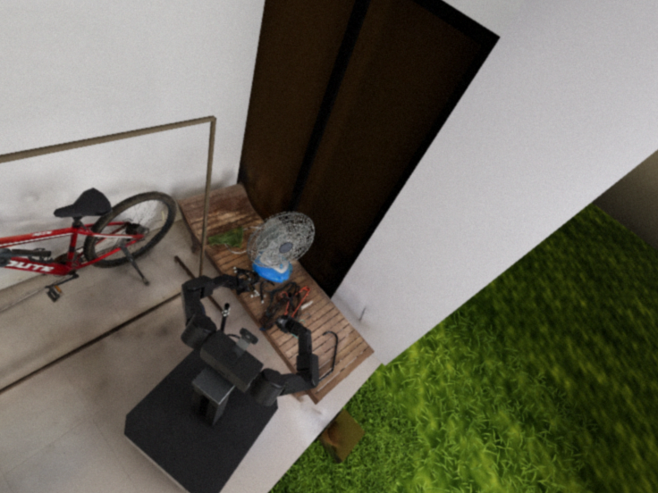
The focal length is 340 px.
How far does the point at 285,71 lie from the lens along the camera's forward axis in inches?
83.09

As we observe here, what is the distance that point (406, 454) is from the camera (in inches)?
93.65

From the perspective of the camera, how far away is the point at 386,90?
1.72 metres

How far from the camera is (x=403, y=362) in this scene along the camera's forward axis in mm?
2822

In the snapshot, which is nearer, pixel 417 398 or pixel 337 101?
pixel 337 101

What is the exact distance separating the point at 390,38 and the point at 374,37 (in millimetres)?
92

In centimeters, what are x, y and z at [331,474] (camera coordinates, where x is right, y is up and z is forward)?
(1.4, -145.6, 215.8)

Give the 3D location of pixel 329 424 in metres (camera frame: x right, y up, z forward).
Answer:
(0.003, -1.202, 2.279)

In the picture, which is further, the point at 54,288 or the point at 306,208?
the point at 306,208

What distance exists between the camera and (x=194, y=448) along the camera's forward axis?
1.72 metres

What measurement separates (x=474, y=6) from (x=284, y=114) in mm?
1313

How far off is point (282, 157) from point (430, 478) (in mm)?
2490

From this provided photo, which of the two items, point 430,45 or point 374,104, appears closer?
point 430,45

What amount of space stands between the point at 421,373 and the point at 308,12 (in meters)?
2.68

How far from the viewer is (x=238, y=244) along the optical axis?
8.087ft

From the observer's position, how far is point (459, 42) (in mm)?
1408

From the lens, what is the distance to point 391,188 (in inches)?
76.82
